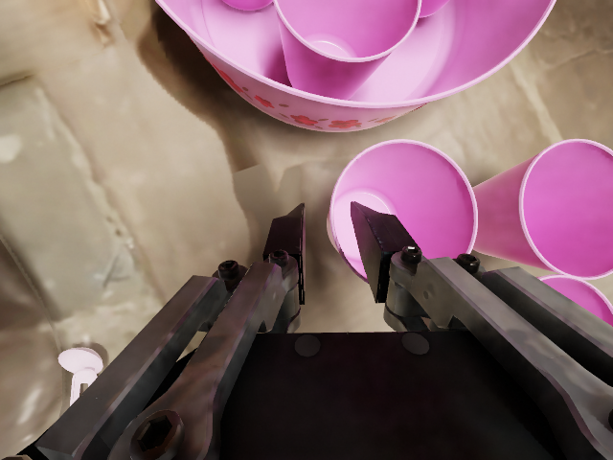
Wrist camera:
1. lateral offset of the surface at (385,145) from the gripper fingers in meters?
right 0.030
2. If the end effector wanted to touch the surface at (326,65), how should it shift along each of its own axes in meters?
left 0.001, then up 0.066, then forward 0.037
3. Along the tool's pointing axis, how far past the tip is the surface at (385,145) in meters? Just the number.
0.014
4. Using the camera on the wrist, should the hand be nudged up or down to point right at the surface at (593,248)?
down
5. how far left or right do the fingers have to go to be in line with the surface at (593,248)
Measure in meters.
right 0.169
6. How far ahead of your fingertips is the surface at (593,248), counting only the way the gripper faces in meters? Just the number.
0.013
